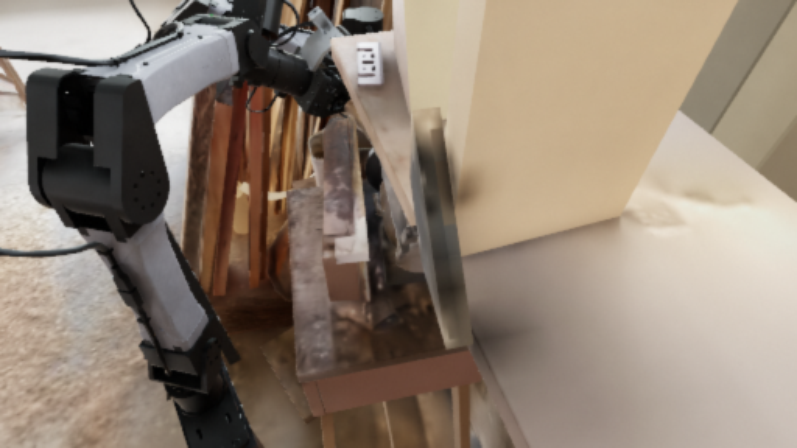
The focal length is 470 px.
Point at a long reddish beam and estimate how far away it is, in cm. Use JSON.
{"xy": [256, 213], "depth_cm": 169.4}
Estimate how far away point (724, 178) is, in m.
0.433
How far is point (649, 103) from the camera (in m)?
0.304
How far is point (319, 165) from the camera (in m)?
1.008
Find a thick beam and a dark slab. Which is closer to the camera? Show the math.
Thick beam: at (196, 154), depth ~ 138.4 cm
Dark slab: at (442, 277), depth ~ 32.4 cm
Compare the depths: 32.4 < 138.4
Closer to the camera: dark slab
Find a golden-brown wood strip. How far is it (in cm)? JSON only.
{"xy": [288, 142], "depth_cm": 198.0}
